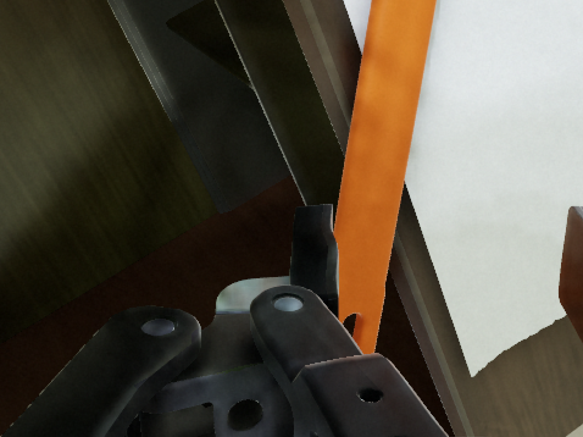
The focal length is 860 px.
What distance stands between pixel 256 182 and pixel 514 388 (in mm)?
251

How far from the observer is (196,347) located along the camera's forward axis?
0.120 m

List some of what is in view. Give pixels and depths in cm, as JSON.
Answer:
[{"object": "spatula", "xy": [389, 82], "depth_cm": 22.9}]

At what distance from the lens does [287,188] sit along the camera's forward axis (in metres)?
0.530

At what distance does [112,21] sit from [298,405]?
0.389 m

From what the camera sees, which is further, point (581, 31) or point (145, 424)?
point (581, 31)

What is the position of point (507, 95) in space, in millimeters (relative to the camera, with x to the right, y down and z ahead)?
(66, -37, 258)

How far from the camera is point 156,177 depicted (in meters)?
0.509

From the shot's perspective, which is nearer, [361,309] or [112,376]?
[112,376]

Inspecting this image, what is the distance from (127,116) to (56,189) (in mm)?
57

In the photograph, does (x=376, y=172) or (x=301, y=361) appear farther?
(x=376, y=172)

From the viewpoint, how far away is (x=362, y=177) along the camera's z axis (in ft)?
0.785

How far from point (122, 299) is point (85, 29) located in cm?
15.5

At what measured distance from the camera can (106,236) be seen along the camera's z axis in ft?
1.677

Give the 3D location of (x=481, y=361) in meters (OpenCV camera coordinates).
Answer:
(0.067, 0.050, 0.303)

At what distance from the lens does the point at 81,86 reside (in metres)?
0.467

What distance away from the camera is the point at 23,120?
18.17 inches

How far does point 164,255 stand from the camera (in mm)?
521
